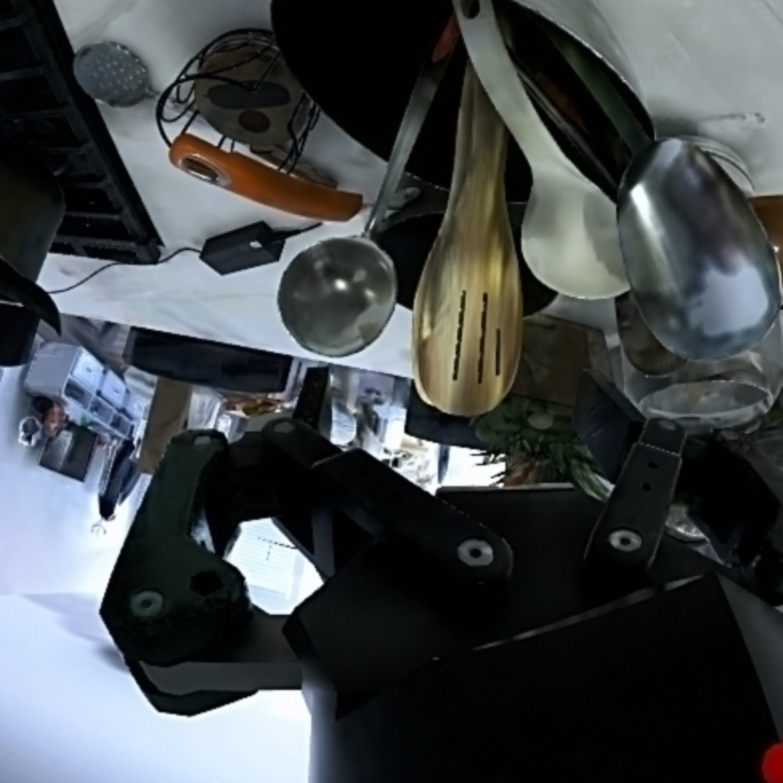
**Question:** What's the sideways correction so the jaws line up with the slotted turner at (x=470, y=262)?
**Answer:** Right by 0.024 m

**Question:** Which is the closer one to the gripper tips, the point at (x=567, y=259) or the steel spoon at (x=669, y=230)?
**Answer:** The steel spoon at (x=669, y=230)

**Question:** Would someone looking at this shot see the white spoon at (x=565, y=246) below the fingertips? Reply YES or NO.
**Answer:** NO

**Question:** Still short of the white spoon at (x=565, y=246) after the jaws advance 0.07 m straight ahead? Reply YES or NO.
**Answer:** YES

